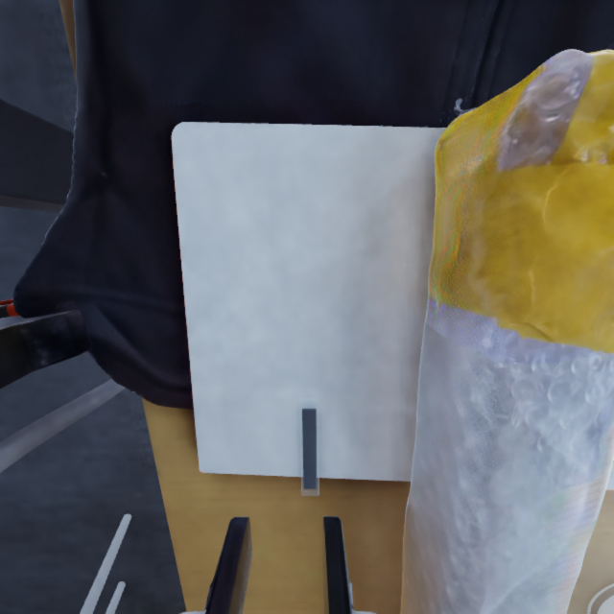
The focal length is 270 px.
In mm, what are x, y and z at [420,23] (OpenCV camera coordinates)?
(50, -124, 118)

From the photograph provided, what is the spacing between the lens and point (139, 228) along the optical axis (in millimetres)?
143

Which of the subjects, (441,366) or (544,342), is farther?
(441,366)

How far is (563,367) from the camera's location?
8.7cm

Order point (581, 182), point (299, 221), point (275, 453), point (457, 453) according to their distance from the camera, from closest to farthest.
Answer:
point (581, 182) → point (457, 453) → point (299, 221) → point (275, 453)

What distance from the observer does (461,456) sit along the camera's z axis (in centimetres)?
10.5

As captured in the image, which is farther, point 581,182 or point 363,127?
point 363,127

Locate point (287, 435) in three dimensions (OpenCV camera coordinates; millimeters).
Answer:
(-12, 79, 166)

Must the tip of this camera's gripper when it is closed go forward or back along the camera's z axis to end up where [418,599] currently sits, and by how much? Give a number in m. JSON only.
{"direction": "forward", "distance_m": 0.038}

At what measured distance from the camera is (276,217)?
0.441 ft

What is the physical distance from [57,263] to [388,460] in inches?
8.39

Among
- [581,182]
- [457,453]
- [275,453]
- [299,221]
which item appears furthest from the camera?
[275,453]

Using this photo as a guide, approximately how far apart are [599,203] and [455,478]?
0.348ft

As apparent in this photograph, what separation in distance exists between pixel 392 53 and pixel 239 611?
225mm

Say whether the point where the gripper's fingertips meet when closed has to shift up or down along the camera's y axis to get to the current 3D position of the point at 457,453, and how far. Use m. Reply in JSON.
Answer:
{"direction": "up", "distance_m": 0.031}

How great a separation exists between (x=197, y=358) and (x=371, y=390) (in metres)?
0.102

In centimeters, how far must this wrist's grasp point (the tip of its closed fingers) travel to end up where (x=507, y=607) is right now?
10.0

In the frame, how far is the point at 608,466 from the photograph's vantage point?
0.336 feet

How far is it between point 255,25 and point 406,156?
0.083 meters

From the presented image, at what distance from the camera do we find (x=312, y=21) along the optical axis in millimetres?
113

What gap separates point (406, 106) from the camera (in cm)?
12.8

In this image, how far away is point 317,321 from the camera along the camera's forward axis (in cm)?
14.7

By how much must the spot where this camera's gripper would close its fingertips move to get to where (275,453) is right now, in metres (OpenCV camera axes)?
(-0.012, 0.003, 0.064)

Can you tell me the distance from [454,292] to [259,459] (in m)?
0.150

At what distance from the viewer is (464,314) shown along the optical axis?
9.7cm

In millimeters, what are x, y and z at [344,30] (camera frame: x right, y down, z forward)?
(17, -121, 118)

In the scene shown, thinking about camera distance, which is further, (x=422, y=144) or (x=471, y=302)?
(x=422, y=144)
